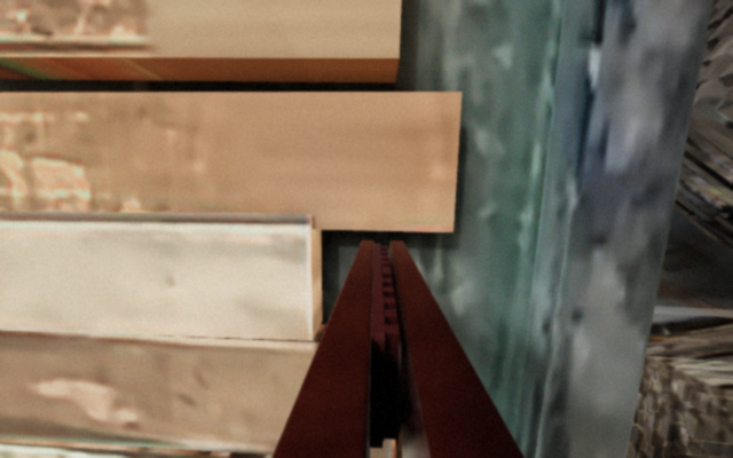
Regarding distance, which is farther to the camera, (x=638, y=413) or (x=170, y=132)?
(x=638, y=413)

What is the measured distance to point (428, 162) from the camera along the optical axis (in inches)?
3.75

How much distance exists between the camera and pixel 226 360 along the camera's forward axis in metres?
0.109

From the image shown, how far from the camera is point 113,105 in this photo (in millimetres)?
98

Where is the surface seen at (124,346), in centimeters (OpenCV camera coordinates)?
(-11.2, 5.4, 11.0)

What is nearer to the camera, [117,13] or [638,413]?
[117,13]

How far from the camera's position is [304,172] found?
0.321ft

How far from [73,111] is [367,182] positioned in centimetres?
12.5

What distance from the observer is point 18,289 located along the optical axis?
0.355ft

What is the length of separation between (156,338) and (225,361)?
3.3cm

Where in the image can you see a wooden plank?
[211, 265]

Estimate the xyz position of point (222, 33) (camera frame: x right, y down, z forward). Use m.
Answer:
(-0.055, -0.075, 0.092)

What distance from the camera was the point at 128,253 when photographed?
10.4 centimetres

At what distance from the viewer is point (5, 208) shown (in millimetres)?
106

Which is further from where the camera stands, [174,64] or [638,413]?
[638,413]

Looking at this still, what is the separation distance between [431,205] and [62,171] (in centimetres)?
15.8

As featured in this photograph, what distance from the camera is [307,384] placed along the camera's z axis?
0.025 meters

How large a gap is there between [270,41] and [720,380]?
138.3 cm
